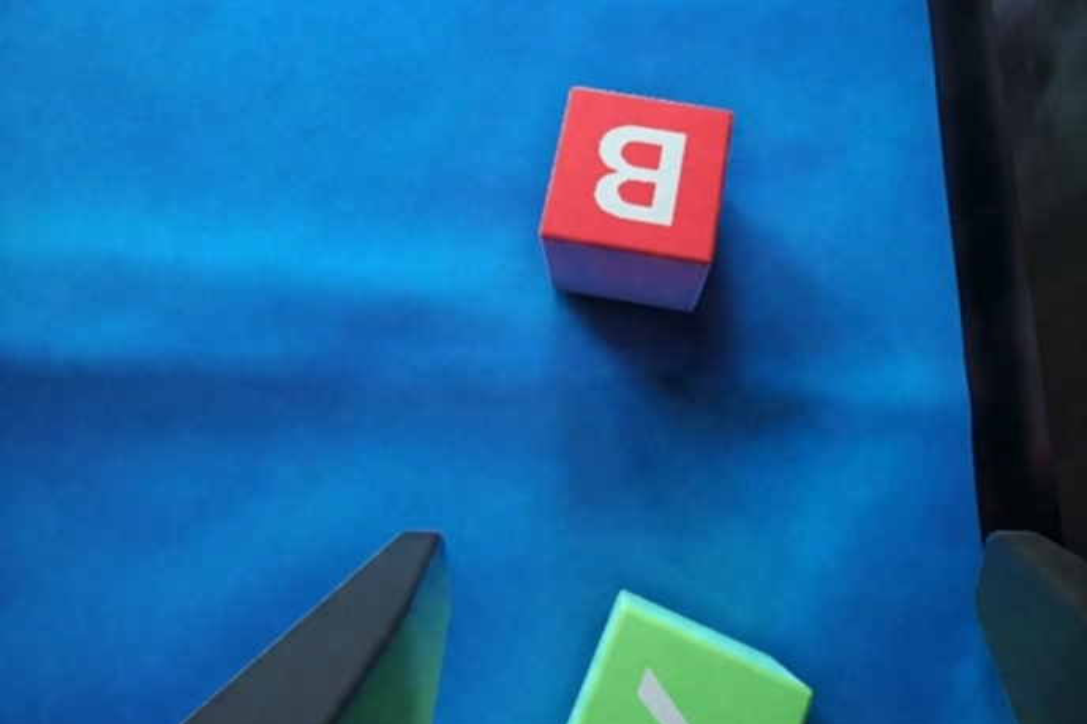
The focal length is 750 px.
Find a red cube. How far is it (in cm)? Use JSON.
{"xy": [621, 185], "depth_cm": 12.9}
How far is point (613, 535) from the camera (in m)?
0.14
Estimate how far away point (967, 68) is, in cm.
17.3
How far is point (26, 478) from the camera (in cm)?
14.6
